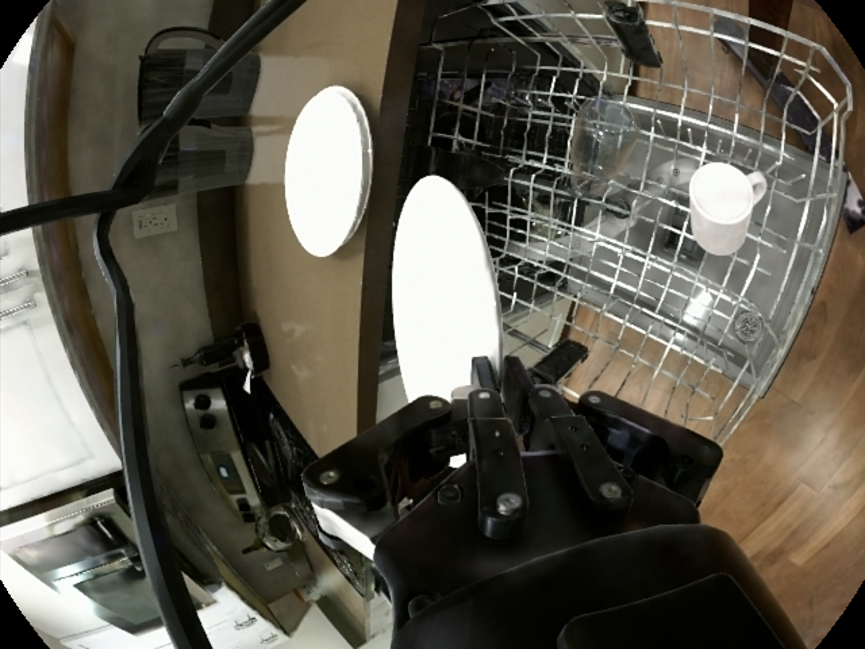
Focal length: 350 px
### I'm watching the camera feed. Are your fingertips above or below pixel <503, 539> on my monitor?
above

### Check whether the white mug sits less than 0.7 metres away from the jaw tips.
yes

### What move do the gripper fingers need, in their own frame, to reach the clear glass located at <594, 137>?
right by 0.144 metres / up by 0.176 metres / forward by 0.209 metres

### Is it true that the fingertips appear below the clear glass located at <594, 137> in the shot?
yes

